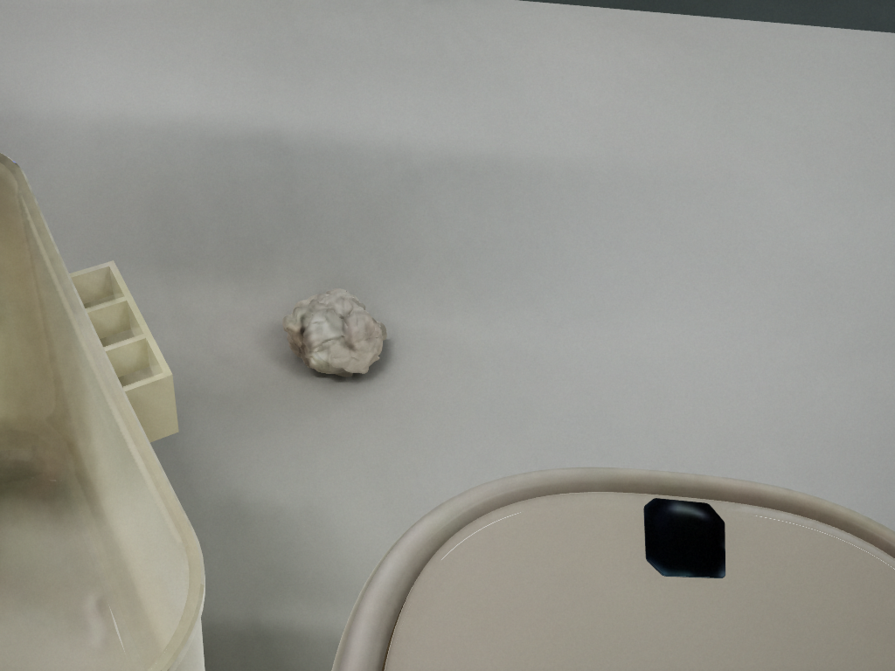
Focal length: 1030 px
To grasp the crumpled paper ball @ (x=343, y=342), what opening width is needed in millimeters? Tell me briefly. About 38 millimetres, judging by the image.
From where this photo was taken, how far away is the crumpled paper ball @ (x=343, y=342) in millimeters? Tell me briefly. About 404 millimetres.
